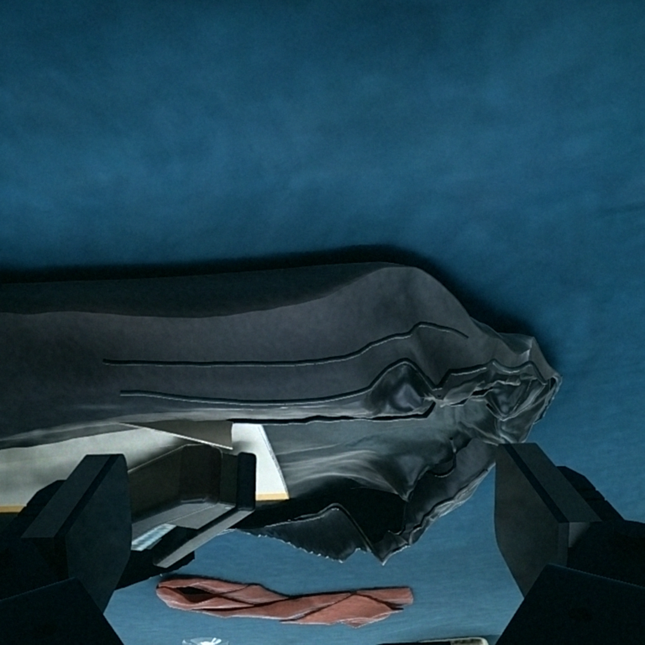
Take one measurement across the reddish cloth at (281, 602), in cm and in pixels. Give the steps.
Real size: about 22.3 cm
Edge pixels: (158, 596), (403, 608)
Size in pixels = sqrt((403 - 158)^2 + (608 - 596)^2) = 245 px
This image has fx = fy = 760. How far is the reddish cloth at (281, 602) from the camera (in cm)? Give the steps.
Depth = focal length * real size / size in pixels = 760 * 22.3 / 245 = 69.2 cm
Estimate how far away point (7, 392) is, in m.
0.269
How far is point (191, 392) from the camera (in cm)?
26.6
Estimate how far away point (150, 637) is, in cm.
81.4
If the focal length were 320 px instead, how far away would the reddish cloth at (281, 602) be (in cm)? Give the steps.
Depth = focal length * real size / size in pixels = 320 * 22.3 / 245 = 29.1 cm
